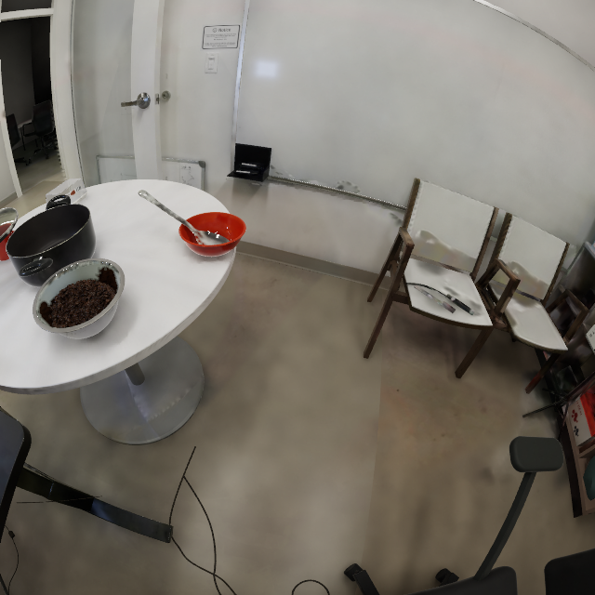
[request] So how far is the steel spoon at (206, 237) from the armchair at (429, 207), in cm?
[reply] 113.4 centimeters
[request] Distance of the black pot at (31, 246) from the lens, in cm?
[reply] 57.8 centimeters
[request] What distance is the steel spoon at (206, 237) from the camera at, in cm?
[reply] 71.3 centimeters
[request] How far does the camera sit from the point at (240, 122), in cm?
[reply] 135.5 centimeters
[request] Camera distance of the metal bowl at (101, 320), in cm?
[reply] 43.8 centimeters
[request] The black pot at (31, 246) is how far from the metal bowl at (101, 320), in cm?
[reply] 45.4 centimeters
